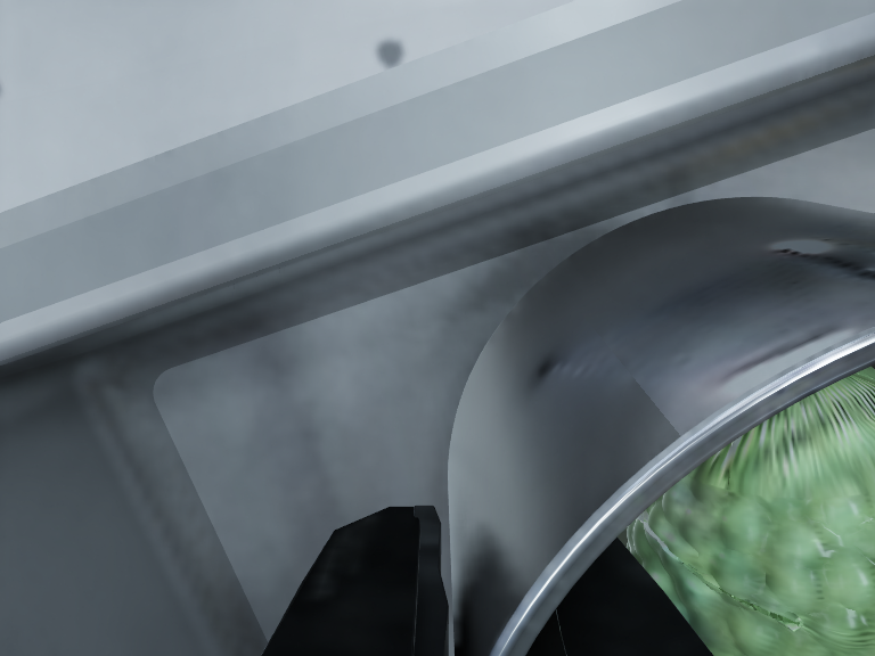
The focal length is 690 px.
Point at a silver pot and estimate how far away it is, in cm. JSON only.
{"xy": [769, 285], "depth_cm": 5.9}
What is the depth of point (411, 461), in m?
0.154
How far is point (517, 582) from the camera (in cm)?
5.5
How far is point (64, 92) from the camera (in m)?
0.073
